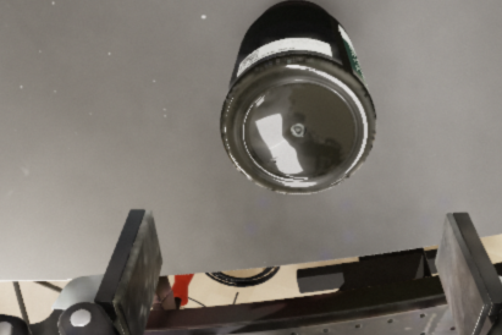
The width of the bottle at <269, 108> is 6.0 cm.
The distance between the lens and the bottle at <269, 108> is 18.9 cm.
